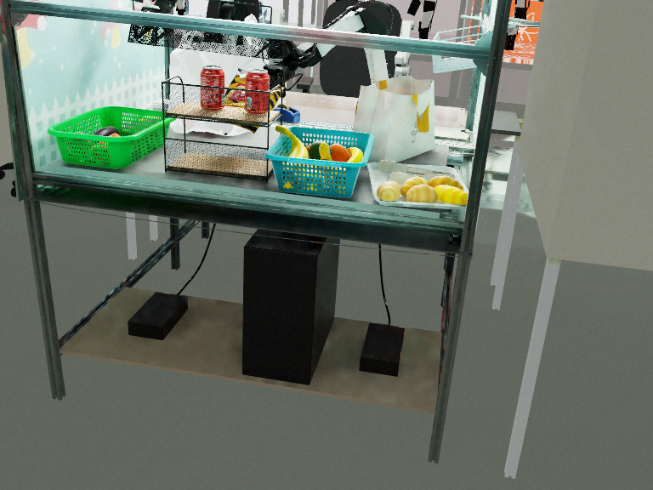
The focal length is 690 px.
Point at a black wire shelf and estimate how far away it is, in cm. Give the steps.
Position in the image: (211, 163)
Edges: (215, 176), (223, 87)
Span in pixels = sqrt((223 - 215)^2 + (176 - 87)^2) = 89 px
Actual span ≈ 24.5 cm
Depth = focal length * actual span / span in pixels = 690 * 24.5 / 89 = 189.9 cm
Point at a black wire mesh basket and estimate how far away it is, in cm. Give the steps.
Position in the image: (271, 47)
Edges: (128, 34), (283, 50)
Span in pixels = sqrt((283 - 128)^2 + (50 - 34)^2) = 156 px
Actual span ≈ 39.2 cm
Depth = focal length * actual span / span in pixels = 690 * 39.2 / 156 = 173.4 cm
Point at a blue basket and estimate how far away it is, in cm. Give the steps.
Position in the image: (351, 173)
Edges: (265, 156), (363, 166)
Span in pixels = sqrt((363 - 265)^2 + (166 - 156)^2) = 99 px
Actual span ≈ 25.2 cm
Depth = focal length * actual span / span in pixels = 690 * 25.2 / 99 = 175.6 cm
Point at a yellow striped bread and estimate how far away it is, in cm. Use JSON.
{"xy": [457, 196], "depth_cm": 175.2}
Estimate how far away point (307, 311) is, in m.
1.951
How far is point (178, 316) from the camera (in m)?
2.337
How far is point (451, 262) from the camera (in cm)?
284.6
